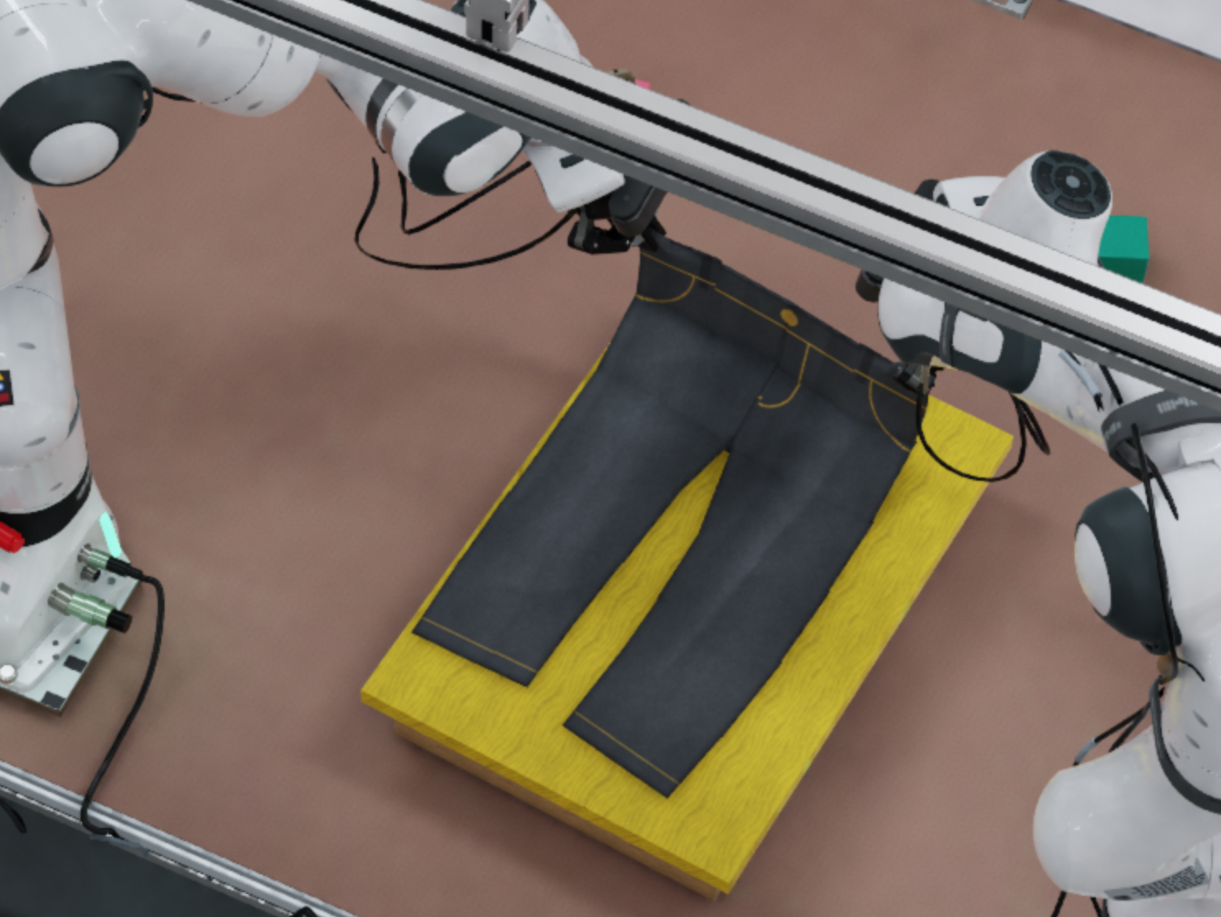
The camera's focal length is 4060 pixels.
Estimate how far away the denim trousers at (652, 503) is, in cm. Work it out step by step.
Real size ≈ 29.1 cm
Opposite edges: (545, 441), (822, 602)
Size in the image = sqrt((822 - 545)^2 + (602 - 441)^2) = 320 px
Distance from the camera = focal length * real size / size in the image = 4060 * 29.1 / 320 = 369.2 cm
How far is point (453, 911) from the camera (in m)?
3.45
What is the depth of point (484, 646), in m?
3.48
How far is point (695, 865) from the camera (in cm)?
339.0
